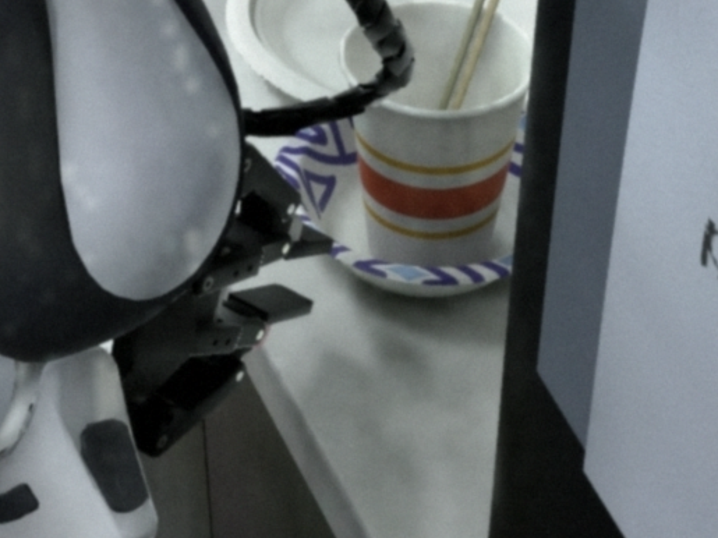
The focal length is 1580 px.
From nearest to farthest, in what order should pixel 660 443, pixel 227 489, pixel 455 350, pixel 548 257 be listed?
pixel 660 443, pixel 548 257, pixel 455 350, pixel 227 489

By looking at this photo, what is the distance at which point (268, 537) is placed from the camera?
91.6 cm

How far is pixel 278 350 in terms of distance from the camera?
725 mm

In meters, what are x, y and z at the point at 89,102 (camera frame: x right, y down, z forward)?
(-0.060, -0.037, 0.349)

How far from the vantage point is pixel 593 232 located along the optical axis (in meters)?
0.361

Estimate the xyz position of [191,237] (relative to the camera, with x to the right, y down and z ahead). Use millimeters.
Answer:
(-40, -8, 382)

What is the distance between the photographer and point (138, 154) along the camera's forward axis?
0.359 m

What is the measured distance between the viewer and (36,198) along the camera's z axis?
347mm

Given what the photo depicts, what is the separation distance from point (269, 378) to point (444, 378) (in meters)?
0.080

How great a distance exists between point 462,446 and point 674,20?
40.7cm

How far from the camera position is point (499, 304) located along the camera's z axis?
749 mm

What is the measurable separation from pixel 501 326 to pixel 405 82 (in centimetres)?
30.6

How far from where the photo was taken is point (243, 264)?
613 mm

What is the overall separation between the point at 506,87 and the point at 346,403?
0.540ft

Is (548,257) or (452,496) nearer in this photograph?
(548,257)

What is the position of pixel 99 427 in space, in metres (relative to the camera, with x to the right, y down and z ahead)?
(-0.082, 0.050, 0.500)

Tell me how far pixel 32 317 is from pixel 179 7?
8.1cm

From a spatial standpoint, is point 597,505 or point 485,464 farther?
point 485,464

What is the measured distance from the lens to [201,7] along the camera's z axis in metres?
0.381

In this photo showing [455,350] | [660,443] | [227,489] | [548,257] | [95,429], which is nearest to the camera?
[660,443]

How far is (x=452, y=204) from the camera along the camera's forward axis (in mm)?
713

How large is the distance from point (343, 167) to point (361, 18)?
0.399 metres
